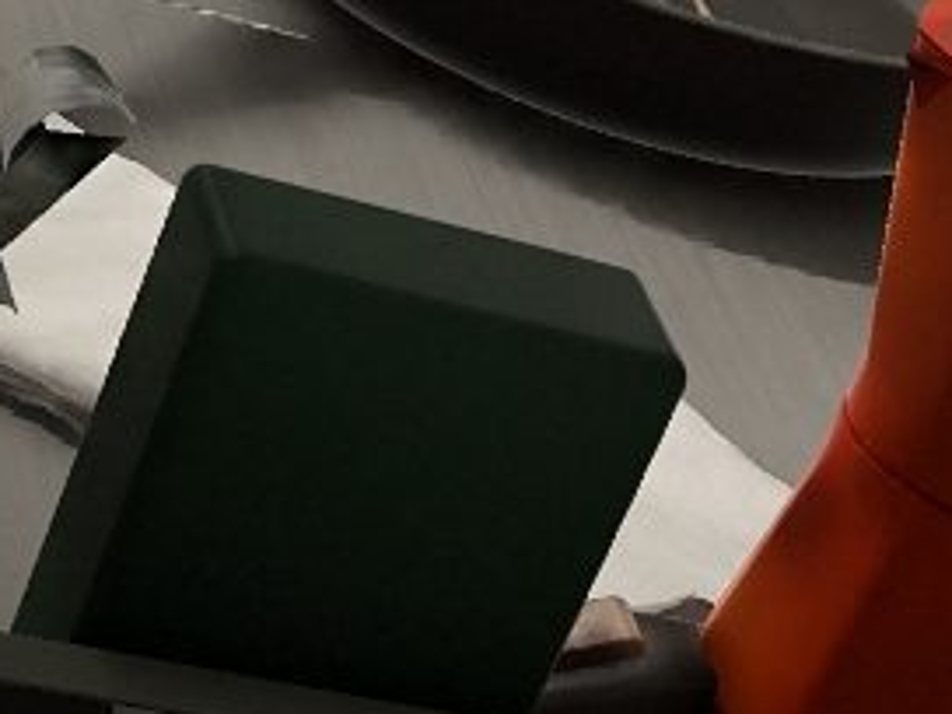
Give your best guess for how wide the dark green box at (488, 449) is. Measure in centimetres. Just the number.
10.4

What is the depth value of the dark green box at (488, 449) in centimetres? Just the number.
111.5

